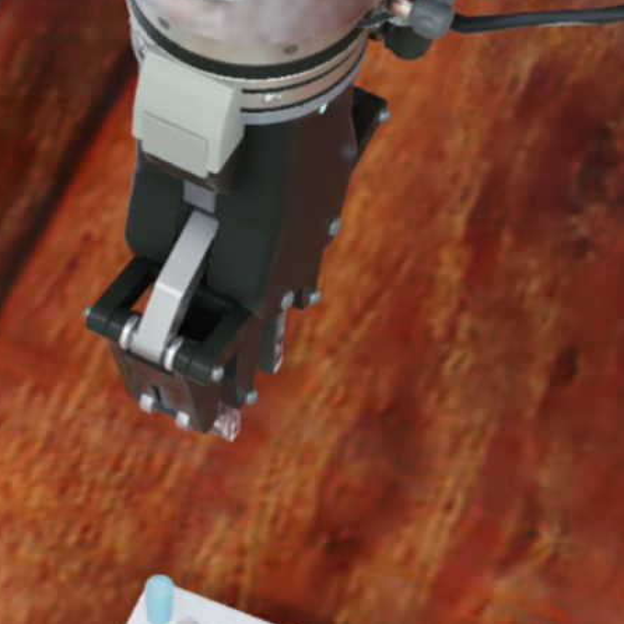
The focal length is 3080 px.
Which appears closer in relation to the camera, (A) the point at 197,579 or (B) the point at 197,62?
(B) the point at 197,62

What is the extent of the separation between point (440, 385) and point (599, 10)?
12.61 inches

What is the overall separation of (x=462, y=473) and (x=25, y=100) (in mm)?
239

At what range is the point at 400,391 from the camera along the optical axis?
3.821ft

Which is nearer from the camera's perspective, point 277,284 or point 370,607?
point 277,284

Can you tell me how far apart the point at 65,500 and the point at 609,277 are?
0.232 metres

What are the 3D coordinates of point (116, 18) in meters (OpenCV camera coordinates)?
(-0.080, -0.120, 1.257)

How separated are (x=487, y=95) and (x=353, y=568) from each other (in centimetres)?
22.6

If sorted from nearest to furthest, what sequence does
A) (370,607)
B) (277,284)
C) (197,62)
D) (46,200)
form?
1. (197,62)
2. (277,284)
3. (370,607)
4. (46,200)

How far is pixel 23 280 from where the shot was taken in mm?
1184

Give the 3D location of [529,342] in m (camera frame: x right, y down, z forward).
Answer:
(0.083, 0.012, 1.180)

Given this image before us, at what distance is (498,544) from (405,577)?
37mm

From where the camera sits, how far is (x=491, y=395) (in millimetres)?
1166

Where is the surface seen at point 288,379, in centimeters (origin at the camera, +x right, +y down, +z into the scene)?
(-0.9, 2.6, 116.5)

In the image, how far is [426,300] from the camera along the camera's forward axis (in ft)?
3.898

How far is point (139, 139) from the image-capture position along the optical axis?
878mm

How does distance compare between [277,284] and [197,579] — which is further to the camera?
[197,579]

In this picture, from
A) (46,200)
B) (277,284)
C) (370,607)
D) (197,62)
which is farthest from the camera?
(46,200)

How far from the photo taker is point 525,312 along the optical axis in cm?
118.7

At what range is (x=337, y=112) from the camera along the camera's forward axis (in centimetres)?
91.6

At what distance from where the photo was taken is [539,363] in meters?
1.175

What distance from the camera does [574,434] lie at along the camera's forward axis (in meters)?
1.158

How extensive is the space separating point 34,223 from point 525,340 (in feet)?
0.643
